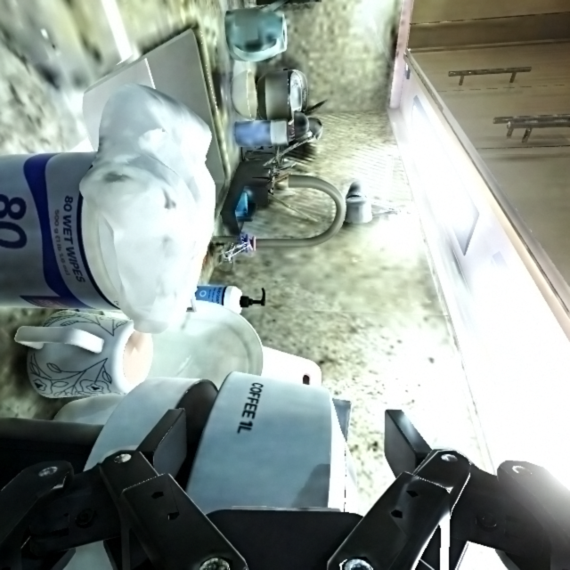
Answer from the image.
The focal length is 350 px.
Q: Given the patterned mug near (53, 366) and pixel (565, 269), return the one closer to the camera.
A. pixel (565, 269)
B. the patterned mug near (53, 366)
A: B. the patterned mug near (53, 366)
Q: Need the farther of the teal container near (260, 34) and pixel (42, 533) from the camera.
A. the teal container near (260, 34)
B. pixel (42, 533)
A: A. the teal container near (260, 34)
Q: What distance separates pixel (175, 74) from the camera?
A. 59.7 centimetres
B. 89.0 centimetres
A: B. 89.0 centimetres
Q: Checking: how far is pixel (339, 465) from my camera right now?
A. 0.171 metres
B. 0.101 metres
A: A. 0.171 metres
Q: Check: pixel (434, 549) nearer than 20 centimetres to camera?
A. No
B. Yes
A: B. Yes
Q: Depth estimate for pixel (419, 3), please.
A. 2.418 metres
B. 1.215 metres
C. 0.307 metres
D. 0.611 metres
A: B. 1.215 metres
